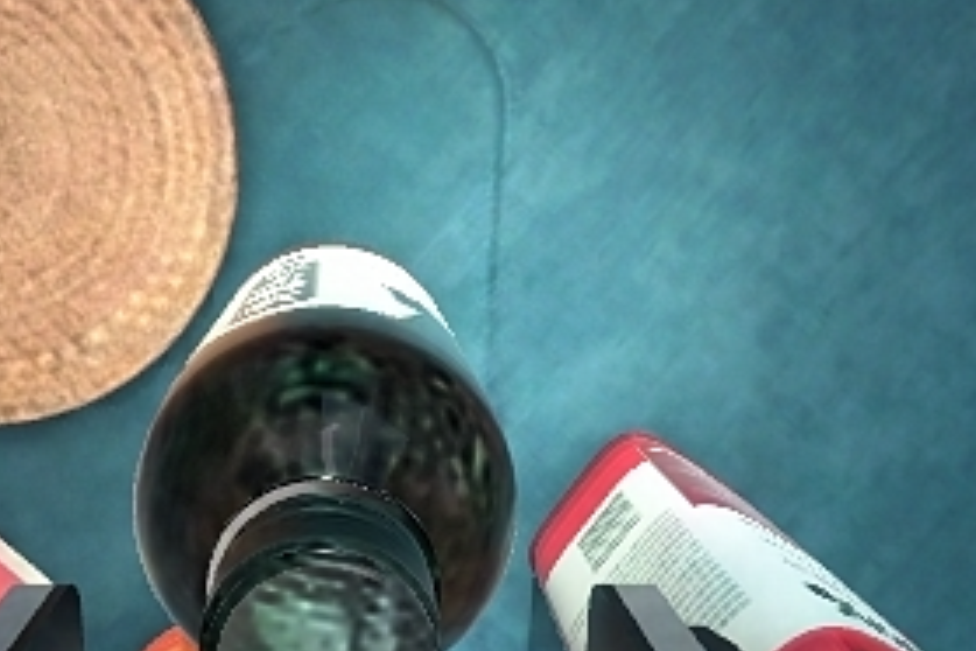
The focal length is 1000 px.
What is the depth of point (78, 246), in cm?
28.9
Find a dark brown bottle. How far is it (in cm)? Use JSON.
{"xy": [362, 397], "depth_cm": 14.5}
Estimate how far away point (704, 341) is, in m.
0.306
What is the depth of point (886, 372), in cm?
30.9
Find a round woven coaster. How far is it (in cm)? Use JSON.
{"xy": [26, 232], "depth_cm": 28.8}
